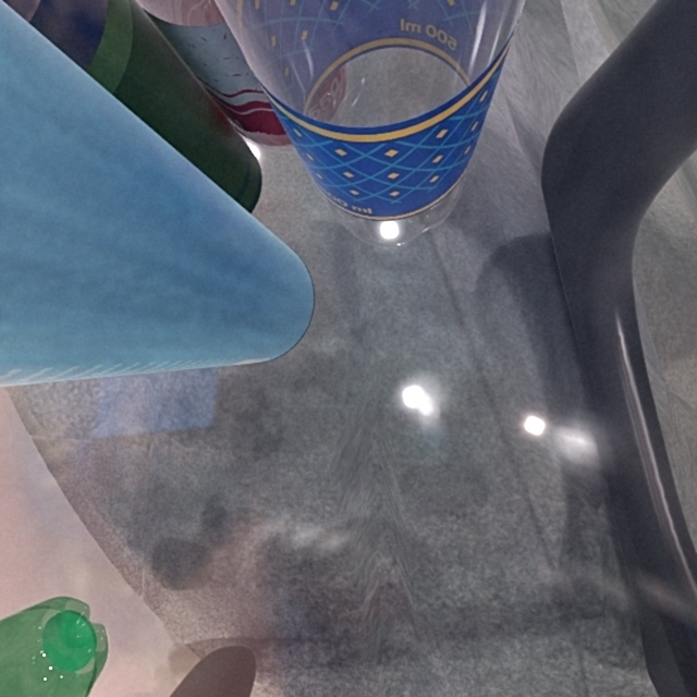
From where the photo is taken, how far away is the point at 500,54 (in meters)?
0.081

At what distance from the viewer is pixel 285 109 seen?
3.48 inches

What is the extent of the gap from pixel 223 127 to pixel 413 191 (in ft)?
0.303

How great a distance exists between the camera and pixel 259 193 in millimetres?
202

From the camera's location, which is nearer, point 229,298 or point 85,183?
point 85,183

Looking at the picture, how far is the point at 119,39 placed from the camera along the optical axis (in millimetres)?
103

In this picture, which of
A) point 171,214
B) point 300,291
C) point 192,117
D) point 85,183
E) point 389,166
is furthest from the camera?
point 300,291

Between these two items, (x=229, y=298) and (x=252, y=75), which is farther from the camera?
(x=252, y=75)

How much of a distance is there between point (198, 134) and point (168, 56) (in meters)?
0.024

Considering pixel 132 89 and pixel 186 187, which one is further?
pixel 132 89

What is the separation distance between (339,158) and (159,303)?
57 millimetres

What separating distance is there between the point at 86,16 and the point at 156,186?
0.059 meters

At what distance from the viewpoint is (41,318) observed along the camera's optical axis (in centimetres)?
6.0

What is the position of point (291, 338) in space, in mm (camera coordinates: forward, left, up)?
(188, 28, 5)

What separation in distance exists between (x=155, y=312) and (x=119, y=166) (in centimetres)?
2.9

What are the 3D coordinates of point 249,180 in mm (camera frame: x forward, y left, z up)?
(189, 48, 81)

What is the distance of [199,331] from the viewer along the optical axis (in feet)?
0.348

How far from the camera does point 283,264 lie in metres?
0.156

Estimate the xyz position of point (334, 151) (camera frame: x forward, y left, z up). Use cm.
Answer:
(9.7, 0.3, 4.9)

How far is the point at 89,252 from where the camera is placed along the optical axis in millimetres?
62

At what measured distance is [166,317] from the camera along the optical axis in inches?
3.47

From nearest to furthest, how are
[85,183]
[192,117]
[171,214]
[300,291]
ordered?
[85,183] → [171,214] → [192,117] → [300,291]
